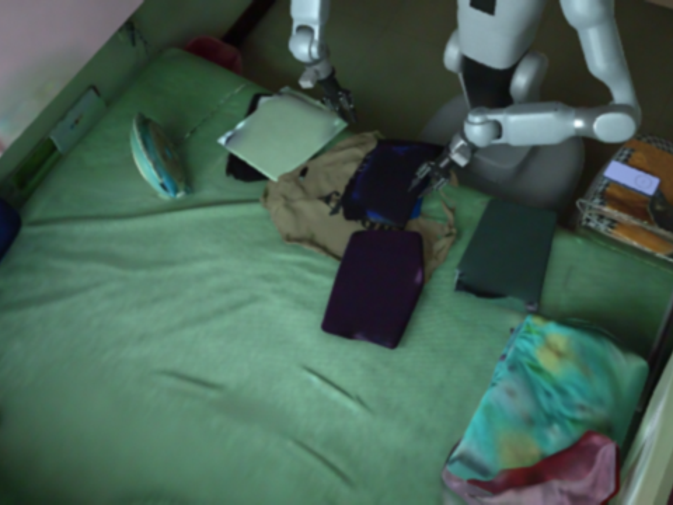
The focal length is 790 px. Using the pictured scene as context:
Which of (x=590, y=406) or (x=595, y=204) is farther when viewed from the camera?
(x=595, y=204)

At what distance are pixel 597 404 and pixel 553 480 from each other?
22.8cm

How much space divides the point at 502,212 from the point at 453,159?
35.8cm

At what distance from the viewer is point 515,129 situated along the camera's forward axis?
2.054 metres

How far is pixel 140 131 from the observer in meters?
2.345

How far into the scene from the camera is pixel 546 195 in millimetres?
2611

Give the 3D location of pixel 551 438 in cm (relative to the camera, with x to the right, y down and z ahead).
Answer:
(50.3, 43.4, 183.2)

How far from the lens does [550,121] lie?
200.6 cm

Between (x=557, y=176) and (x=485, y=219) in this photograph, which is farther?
(x=557, y=176)

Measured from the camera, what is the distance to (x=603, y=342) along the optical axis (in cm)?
193.6

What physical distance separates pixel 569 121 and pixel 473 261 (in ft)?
1.646

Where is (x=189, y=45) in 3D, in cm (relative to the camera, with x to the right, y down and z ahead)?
(-57.1, -80.6, 308.9)

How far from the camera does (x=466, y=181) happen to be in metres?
2.656

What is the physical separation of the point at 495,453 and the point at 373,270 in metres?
0.644

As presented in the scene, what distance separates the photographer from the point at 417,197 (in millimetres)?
2375

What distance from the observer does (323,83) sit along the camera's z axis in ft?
7.685

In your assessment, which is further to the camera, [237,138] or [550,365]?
[237,138]
